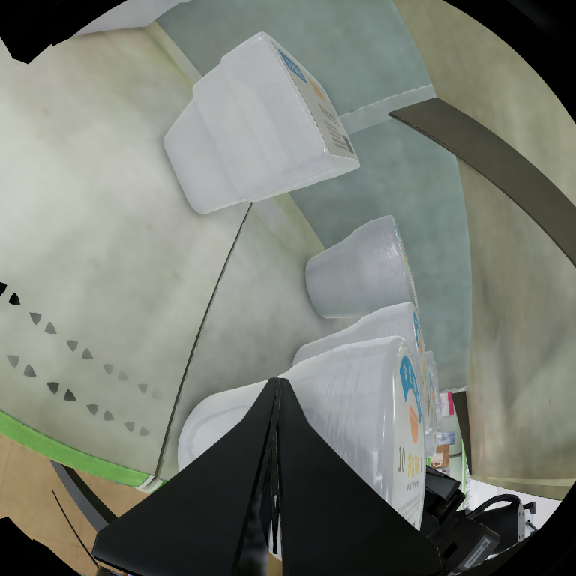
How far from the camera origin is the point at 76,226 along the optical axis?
121 mm

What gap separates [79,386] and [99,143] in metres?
0.16

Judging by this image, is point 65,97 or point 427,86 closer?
point 65,97

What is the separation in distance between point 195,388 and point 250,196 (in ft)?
0.46

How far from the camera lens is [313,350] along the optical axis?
0.28 m

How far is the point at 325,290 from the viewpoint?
349mm

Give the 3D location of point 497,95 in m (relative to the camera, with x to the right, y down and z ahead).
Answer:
(0.146, -0.134, 0.110)

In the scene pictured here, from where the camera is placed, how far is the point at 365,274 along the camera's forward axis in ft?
1.00

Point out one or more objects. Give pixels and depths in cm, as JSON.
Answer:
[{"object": "white round tub pack", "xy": [378, 262], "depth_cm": 29.5}]

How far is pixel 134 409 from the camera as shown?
0.419 ft

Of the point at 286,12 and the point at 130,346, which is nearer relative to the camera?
the point at 130,346

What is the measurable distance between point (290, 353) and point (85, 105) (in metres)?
0.31

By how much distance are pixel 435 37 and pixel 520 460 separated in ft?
1.61

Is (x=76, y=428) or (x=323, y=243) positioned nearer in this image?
(x=76, y=428)

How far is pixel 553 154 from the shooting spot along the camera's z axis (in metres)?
0.08

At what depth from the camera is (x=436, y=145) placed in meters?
0.31

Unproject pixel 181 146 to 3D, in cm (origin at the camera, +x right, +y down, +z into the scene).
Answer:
(-8.6, -11.4, 18.3)

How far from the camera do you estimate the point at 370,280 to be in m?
0.30
